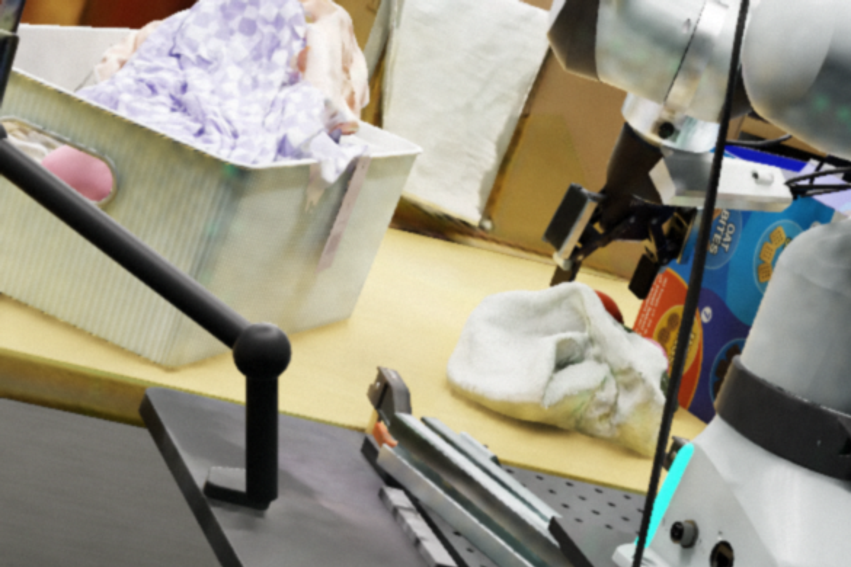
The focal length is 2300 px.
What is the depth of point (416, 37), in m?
2.35
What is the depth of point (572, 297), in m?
1.93
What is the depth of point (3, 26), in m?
1.48
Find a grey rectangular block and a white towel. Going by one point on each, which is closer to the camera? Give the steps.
Grey rectangular block: pixel (413, 534), depth ≈ 149.6 cm
White towel: pixel (569, 340), depth ≈ 189.1 cm
Comparison: 149.6 < 189.1
Answer: grey rectangular block
